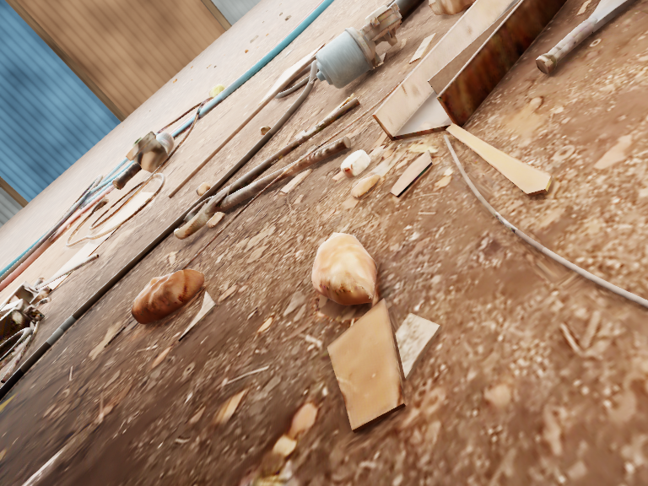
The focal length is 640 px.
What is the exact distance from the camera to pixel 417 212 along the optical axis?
565mm

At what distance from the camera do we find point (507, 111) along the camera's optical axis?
1.961ft

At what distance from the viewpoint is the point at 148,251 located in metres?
1.134

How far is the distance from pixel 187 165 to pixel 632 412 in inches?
56.29

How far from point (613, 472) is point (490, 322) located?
133mm

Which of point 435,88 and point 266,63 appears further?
point 266,63

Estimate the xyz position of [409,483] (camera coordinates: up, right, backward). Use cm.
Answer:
(-12.7, 4.5, -33.5)

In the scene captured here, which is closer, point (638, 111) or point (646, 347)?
point (646, 347)

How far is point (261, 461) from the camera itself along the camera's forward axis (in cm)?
43.9

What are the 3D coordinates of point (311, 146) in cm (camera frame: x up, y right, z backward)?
(14.6, -1.9, -96.3)

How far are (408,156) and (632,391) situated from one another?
0.422m

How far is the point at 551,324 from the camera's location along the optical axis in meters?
0.353

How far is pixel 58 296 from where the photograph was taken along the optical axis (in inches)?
56.05

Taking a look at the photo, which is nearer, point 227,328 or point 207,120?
point 227,328

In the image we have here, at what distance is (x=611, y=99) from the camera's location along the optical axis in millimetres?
491

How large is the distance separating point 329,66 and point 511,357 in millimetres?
764

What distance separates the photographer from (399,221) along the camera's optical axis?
575 millimetres
